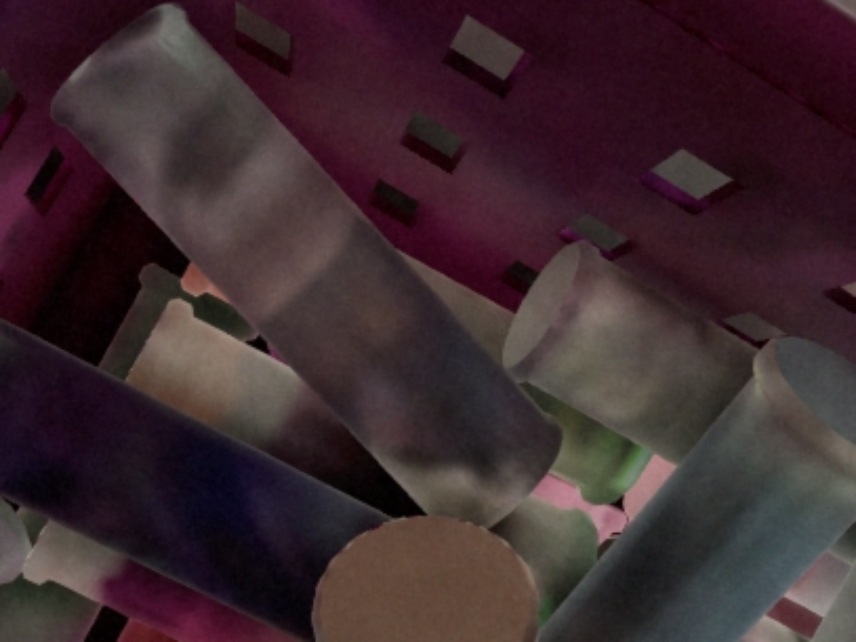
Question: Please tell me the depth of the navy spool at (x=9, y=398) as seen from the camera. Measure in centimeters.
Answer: 11 centimeters

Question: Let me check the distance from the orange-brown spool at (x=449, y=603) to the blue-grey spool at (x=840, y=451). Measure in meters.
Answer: 0.03 meters

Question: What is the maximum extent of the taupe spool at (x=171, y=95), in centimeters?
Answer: 6 centimeters

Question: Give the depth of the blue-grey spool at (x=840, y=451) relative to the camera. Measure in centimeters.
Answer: 10 centimeters

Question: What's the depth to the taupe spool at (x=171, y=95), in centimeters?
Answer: 11 centimeters

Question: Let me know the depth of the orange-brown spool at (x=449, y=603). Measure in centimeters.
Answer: 10 centimeters

